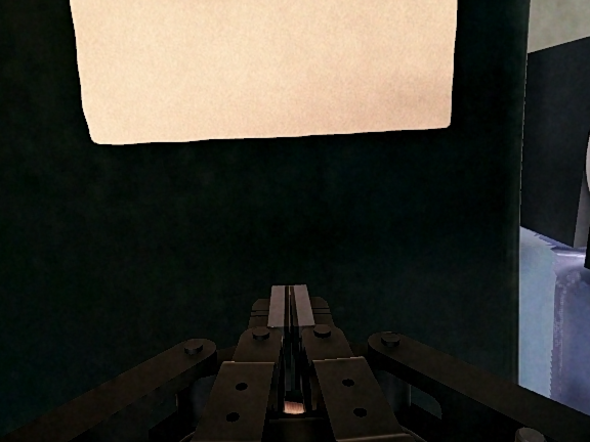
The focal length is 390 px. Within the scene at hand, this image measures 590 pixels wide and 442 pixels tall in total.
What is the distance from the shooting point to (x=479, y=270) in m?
0.275

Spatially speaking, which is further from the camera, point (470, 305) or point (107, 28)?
point (470, 305)

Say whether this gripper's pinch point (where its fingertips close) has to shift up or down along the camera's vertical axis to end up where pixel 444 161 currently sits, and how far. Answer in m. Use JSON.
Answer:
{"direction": "up", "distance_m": 0.076}

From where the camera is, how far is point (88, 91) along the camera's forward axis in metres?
0.223

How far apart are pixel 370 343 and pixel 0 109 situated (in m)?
0.256

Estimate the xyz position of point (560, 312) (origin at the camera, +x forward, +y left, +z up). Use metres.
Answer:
(0.449, -0.305, -0.105)

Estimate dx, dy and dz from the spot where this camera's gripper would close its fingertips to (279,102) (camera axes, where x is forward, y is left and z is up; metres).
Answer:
(0.082, 0.008, 0.107)

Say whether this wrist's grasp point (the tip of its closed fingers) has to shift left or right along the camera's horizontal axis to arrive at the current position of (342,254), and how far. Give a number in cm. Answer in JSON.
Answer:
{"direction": "right", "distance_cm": 3.5}

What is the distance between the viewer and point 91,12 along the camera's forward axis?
8.41 inches

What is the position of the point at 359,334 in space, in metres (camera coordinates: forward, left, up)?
(0.282, -0.046, -0.082)

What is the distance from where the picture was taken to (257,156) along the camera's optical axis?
247 millimetres

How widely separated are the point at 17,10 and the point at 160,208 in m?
0.136

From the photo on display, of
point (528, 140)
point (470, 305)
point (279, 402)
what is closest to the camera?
point (279, 402)

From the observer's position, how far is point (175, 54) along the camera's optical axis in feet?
0.726

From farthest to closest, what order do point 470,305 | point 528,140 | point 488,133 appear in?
point 528,140
point 470,305
point 488,133

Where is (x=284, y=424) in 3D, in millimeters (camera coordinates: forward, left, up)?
(78, 2, -41)

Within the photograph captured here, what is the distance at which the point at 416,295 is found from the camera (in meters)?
0.277

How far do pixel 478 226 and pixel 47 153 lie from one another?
285 mm

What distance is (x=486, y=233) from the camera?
0.269 meters

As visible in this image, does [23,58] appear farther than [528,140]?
No

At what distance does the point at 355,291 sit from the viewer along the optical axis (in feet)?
0.897

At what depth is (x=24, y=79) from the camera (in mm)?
228

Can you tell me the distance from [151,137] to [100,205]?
2.30 inches

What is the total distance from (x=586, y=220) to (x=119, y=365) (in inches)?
13.61

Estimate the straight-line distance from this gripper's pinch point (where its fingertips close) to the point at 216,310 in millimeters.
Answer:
136

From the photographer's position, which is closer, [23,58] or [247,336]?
[247,336]

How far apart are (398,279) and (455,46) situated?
154 mm
